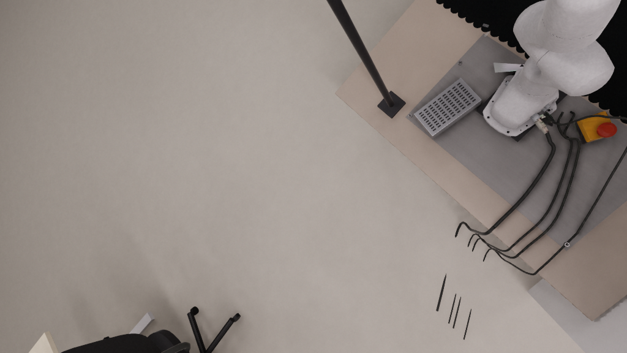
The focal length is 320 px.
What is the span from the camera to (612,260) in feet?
3.219

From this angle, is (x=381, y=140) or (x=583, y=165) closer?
(x=583, y=165)

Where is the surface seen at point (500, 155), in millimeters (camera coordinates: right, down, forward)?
(647, -71, 1120)

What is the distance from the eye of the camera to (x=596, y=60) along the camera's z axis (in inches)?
27.87

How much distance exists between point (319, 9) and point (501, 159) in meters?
1.658

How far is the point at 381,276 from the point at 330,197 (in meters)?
0.557

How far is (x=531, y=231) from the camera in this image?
106.8 cm

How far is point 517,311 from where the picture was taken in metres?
1.616

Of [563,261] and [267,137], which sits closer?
[563,261]

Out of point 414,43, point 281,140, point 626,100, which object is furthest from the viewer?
point 281,140

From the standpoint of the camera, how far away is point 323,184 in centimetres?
208.2

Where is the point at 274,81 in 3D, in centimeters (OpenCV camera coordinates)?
(-27.6, -67.2, 230.1)

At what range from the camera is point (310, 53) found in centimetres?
221.1

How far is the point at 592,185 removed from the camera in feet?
3.328

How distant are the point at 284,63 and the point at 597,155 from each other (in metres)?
1.829

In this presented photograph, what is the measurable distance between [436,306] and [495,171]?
0.966m

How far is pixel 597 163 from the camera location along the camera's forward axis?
39.96 inches
